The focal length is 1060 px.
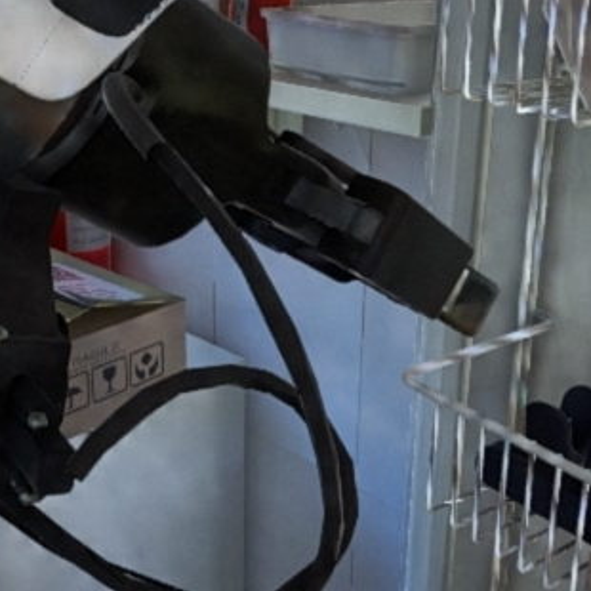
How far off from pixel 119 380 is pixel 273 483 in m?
0.288

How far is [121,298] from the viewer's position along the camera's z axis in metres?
1.158

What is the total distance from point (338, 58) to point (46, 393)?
1.721 ft

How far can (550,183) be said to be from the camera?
1.774 ft

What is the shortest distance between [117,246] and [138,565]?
0.443 metres

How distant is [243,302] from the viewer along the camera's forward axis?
1.307 meters

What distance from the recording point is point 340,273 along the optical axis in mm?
345

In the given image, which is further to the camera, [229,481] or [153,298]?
[229,481]

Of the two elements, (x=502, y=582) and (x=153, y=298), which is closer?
(x=502, y=582)

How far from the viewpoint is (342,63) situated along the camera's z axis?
721mm

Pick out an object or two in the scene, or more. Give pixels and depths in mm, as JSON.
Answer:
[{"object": "white tray", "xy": [351, 48], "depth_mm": 710}]

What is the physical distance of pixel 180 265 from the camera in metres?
1.384

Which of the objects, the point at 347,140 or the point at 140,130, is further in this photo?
the point at 347,140

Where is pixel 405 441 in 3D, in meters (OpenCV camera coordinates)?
(0.120, 0.160, 1.161)

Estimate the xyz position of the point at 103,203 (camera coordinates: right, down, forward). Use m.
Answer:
(-0.054, -0.026, 0.298)

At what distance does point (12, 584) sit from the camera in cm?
116.1

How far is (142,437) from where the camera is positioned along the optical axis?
1.239m

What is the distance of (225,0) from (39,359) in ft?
2.360
